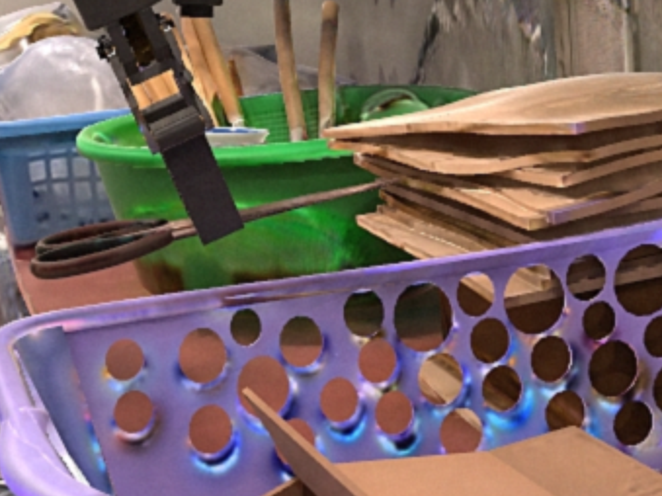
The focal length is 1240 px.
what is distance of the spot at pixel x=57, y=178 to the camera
47.7 in
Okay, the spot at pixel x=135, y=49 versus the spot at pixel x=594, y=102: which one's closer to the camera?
the spot at pixel x=135, y=49
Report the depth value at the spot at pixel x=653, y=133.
26.7 in
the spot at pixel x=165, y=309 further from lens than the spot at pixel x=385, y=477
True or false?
true
